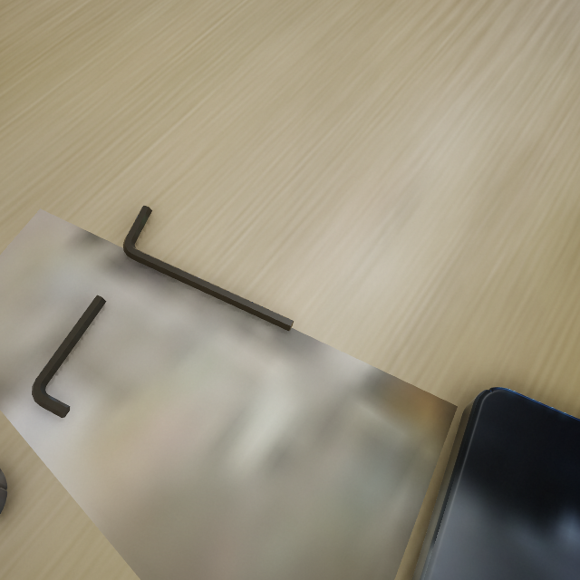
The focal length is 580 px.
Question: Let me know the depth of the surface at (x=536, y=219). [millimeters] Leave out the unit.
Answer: 201

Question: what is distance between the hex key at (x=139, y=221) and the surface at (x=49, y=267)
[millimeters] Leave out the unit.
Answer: 31

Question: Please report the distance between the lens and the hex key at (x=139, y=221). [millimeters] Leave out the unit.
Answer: 187

